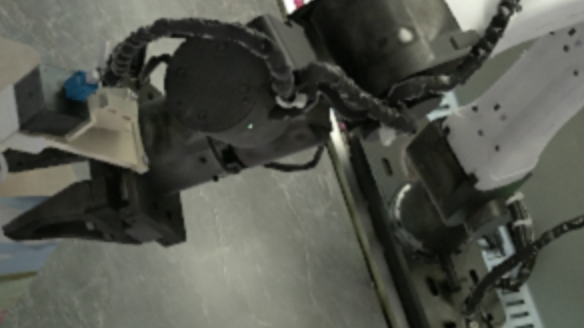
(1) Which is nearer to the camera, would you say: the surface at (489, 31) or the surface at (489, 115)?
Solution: From the camera's viewpoint, the closer of the surface at (489, 31) and the surface at (489, 115) is the surface at (489, 31).
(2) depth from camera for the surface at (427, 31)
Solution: Seen from the camera, the surface at (427, 31) lies at a depth of 1.09m.
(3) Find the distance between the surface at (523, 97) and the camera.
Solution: The surface at (523, 97) lies at roughly 1.35m from the camera.
